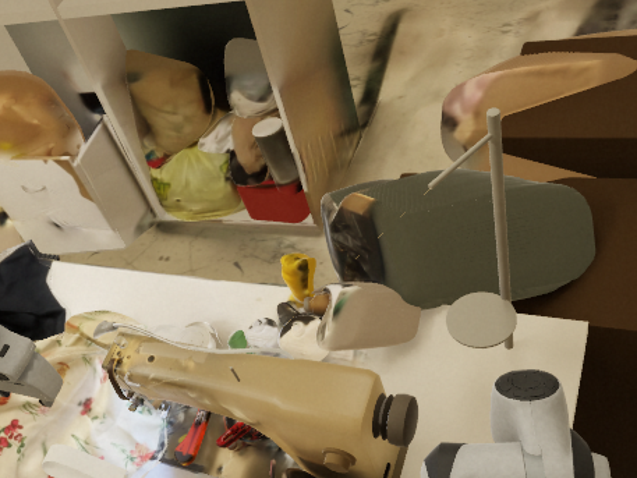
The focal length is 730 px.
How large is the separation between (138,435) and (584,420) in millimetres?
1012

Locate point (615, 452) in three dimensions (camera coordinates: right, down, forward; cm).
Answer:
(66.9, 50.2, 181.0)

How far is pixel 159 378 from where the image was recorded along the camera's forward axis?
3.807ft

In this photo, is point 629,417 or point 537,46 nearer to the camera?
point 629,417

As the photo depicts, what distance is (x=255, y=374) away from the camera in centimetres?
112.1

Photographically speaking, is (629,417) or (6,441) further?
(629,417)

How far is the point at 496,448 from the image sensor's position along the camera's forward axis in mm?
870

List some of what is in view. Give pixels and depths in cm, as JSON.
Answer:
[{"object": "sewing machine", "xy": [282, 404], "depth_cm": 107.9}, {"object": "dark ribbed knob", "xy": [393, 424], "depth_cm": 103.6}, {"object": "grey-beige bag", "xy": [361, 315], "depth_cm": 130.7}, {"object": "white open-topped box", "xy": [59, 190], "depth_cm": 247.9}]

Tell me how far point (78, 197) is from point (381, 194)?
137.6 centimetres

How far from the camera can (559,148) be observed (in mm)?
1760

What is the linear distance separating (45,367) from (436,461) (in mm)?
548

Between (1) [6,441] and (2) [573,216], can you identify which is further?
(2) [573,216]

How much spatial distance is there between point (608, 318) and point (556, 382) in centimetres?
66.7

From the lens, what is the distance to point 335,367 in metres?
1.103

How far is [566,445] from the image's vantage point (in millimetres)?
857

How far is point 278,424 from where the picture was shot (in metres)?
1.110

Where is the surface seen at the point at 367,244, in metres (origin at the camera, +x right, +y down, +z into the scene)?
(0.084, 0.016, 1.439)

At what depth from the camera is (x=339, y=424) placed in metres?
1.044
